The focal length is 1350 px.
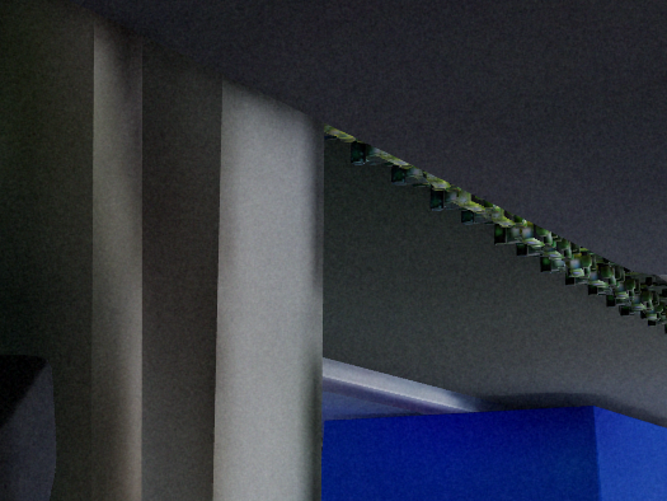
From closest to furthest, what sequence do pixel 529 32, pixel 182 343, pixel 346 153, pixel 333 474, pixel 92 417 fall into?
pixel 92 417
pixel 529 32
pixel 182 343
pixel 346 153
pixel 333 474

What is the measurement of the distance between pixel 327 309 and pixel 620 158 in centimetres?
65.7

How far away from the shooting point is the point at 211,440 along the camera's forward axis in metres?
0.321

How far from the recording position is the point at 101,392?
0.285 metres

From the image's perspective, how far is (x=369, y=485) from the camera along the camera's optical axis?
5.364 feet

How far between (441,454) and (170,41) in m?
1.330

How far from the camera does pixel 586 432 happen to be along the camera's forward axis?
1.518 metres

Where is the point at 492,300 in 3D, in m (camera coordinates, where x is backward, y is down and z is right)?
(-1.008, 0.037, 0.118)

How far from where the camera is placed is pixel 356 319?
42.95 inches

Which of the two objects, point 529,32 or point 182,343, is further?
point 182,343

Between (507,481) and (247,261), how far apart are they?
4.118 feet

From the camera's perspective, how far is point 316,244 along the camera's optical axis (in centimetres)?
37.4

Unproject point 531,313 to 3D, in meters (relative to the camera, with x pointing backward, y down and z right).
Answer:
(-1.059, 0.049, 0.155)

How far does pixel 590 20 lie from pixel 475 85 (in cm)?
4.6

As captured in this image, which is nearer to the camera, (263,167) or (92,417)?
(92,417)

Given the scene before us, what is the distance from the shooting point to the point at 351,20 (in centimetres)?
30.0

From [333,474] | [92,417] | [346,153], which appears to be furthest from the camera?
[333,474]

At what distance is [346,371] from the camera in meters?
1.331

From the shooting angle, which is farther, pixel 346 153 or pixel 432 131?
pixel 346 153

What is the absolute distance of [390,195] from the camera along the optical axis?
0.720 m

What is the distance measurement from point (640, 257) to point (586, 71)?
0.699ft

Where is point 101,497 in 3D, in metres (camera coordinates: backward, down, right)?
(-0.282, 0.052, -0.049)

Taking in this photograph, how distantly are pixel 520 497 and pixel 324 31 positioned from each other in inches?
50.87
